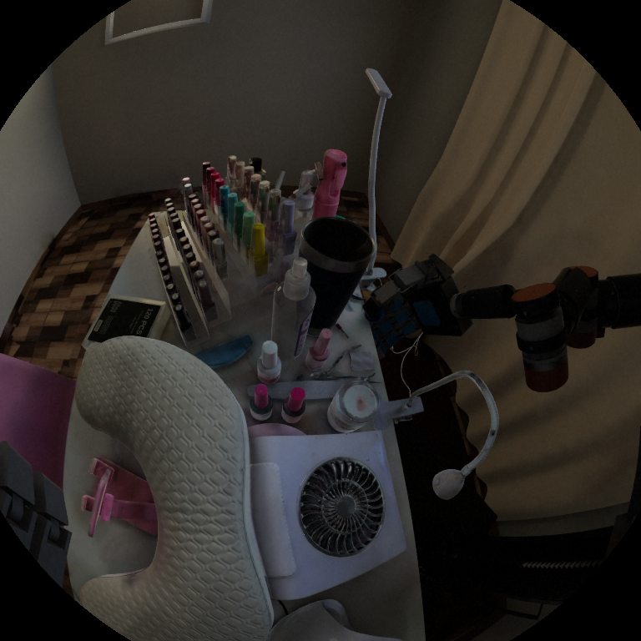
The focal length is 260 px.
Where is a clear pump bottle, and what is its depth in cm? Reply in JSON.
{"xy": [285, 316], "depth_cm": 28.9}
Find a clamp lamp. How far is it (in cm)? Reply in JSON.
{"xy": [370, 278], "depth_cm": 49.0}
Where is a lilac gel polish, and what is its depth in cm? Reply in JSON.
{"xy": [283, 235], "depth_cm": 32.0}
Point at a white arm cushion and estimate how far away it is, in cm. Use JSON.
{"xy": [197, 539], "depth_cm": 12.6}
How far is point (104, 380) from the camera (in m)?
0.198
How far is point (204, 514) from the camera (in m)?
0.139
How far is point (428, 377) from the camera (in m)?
1.299
